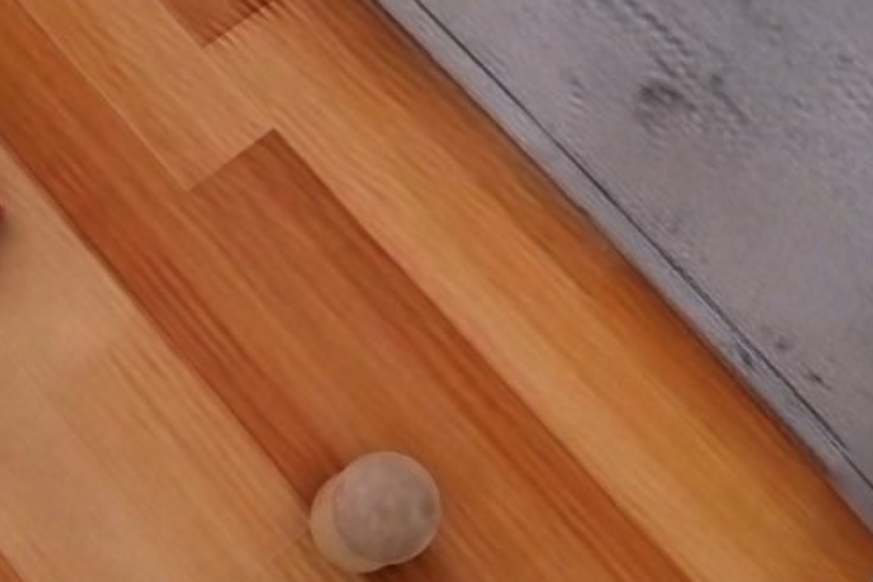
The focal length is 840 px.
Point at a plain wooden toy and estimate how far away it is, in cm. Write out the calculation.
Location: (368, 499)
Edges: (345, 468), (406, 560)
Size in pixels = sqrt((406 - 345)^2 + (560 - 468)^2) = 110 px
True size: about 2.0 cm
Distance = focal length * true size / size in pixels = 840 * 2.0 / 110 = 15.3 cm
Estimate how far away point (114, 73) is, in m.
0.23
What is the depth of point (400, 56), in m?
0.24
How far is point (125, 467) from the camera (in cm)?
20.3
